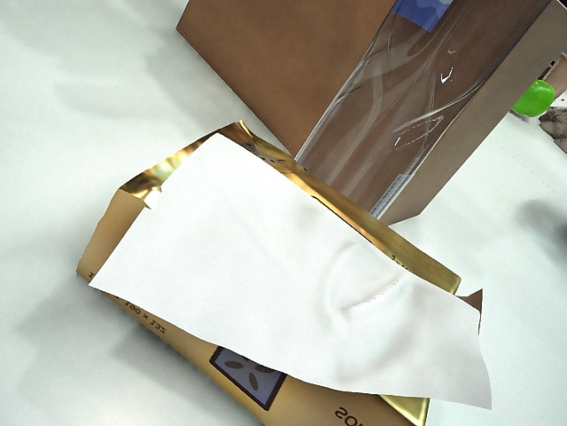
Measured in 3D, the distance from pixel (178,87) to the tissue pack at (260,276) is 9.3 inches.
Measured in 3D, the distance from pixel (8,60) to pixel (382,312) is 9.7 inches.
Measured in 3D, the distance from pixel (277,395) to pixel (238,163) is 3.5 inches.
